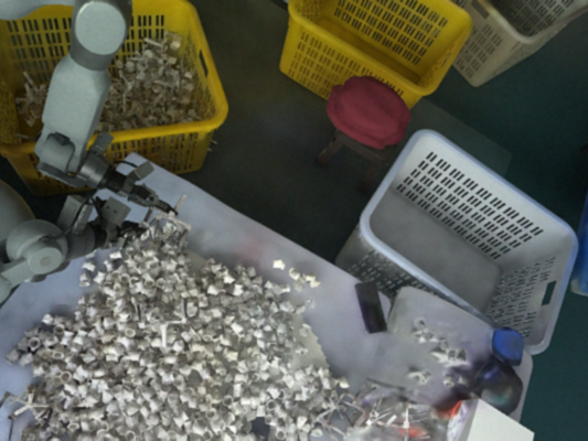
| depth order the yellow basket near (316, 63) vs the spot at pixel (129, 139) - farther | yellow basket near (316, 63) |
| straight-line distance the spot at pixel (566, 350) to the spot at pixel (506, 257) (m) | 0.47 |
| nearest pick (the pale basket near (389, 229), the spot at pixel (72, 345)) | spot at pixel (72, 345) |
